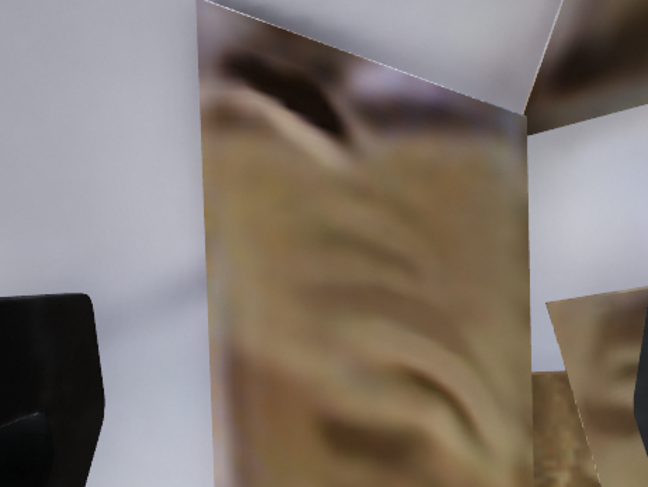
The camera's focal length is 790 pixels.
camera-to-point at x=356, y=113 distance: 9.2 cm
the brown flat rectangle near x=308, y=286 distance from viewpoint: 10.0 cm
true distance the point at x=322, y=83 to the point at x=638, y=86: 3.7 cm
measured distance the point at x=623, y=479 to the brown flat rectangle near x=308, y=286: 5.1 cm
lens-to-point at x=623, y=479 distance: 10.5 cm
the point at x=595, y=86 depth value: 9.1 cm
